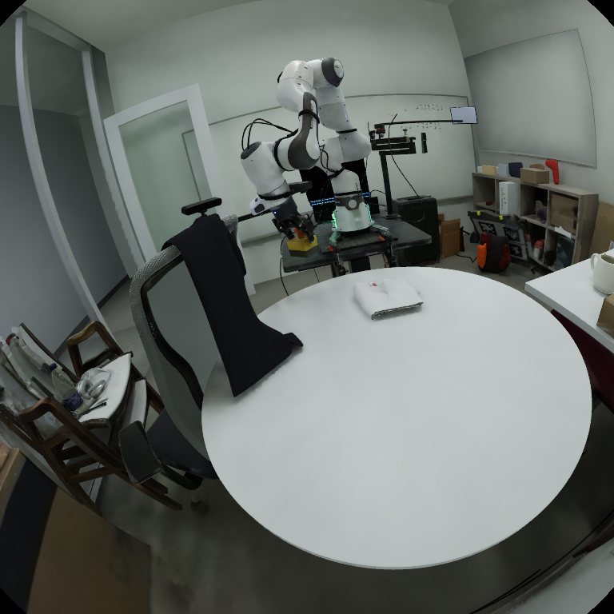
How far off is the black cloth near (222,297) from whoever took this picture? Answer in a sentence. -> The distance between the lens and the black cloth near (222,297) is 54.0 cm.
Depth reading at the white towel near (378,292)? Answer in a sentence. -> From where the picture was taken, the white towel near (378,292) is about 81.7 cm away.
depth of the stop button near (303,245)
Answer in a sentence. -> Looking through the camera, the stop button near (303,245) is about 86.4 cm away.
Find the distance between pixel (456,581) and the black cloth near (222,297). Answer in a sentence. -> distance from pixel (456,581) to the black cloth near (222,297) is roughly 116.1 cm
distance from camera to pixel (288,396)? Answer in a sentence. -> Looking through the camera, pixel (288,396) is about 56.6 cm away.
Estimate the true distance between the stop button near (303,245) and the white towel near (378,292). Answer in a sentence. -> The distance separating the stop button near (303,245) and the white towel near (378,292) is roughly 26.8 cm.
